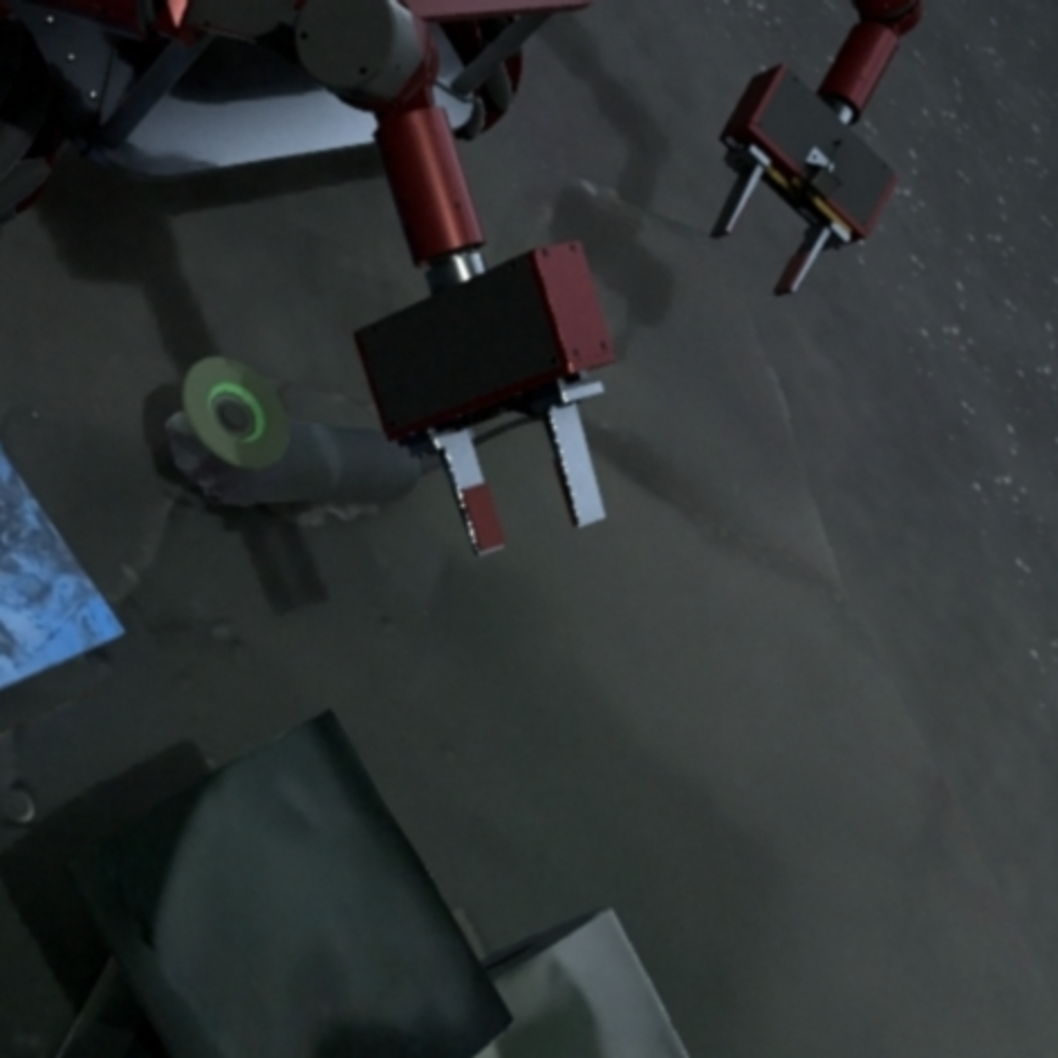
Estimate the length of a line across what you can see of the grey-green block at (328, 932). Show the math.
Actual size ≈ 19.0 cm
Endpoints: (157, 1033), (429, 874)
Size in the image = √((429 - 157)² + (1033 - 874)²) = 315 px
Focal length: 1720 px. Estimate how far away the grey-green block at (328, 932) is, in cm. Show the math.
Distance from the camera = focal length · actual size / size in the image = 1720 · 19.0 / 315 = 103.7 cm
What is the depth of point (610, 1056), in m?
1.10
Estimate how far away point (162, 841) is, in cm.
98.8
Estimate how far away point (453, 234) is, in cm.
102.2
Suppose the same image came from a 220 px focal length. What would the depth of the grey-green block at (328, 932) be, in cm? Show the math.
Distance from the camera = focal length · actual size / size in the image = 220 · 19.0 / 315 = 13.3 cm
